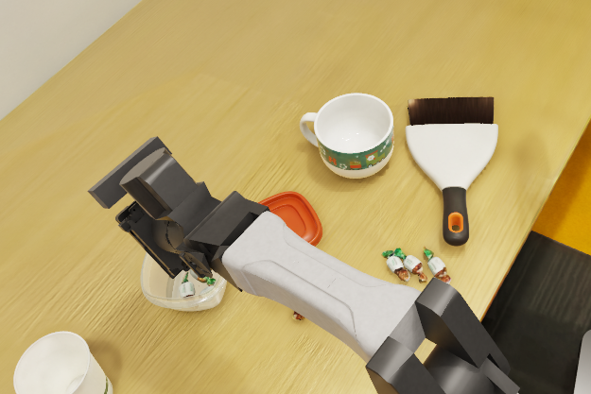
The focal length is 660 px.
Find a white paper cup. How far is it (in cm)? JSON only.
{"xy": [63, 381], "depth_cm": 85.0}
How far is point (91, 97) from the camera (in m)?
1.19
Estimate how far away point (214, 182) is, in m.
1.05
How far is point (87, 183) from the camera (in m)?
1.07
